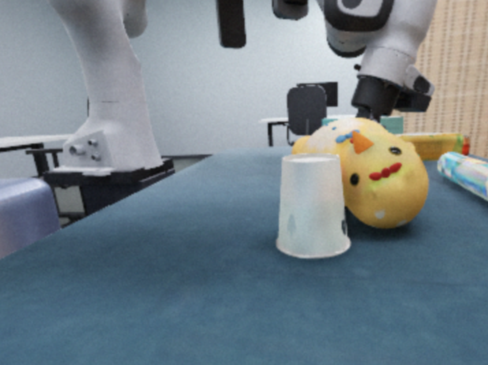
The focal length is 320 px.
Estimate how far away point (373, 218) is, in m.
0.314
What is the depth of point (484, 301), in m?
0.213
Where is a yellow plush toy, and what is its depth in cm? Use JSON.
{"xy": [372, 187], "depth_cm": 30.1}
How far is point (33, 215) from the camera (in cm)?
54.6
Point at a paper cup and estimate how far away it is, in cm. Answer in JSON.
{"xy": [305, 190], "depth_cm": 27.3}
